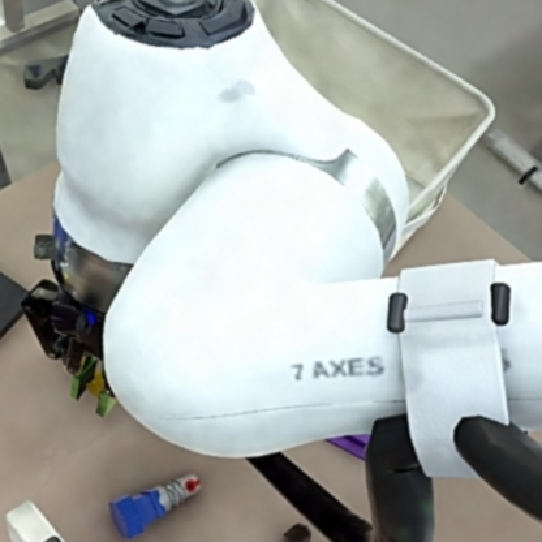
farthest of pixel (495, 525) and pixel (223, 193) = pixel (495, 525)
camera-to-pixel (388, 456) distance (mm) = 231
pixel (314, 48) z distance from camera (mm) = 800
distance pixel (314, 48) to pixel (495, 525) (mm) = 526
pixel (78, 81) to pixel (388, 456) straight line (mm) = 199
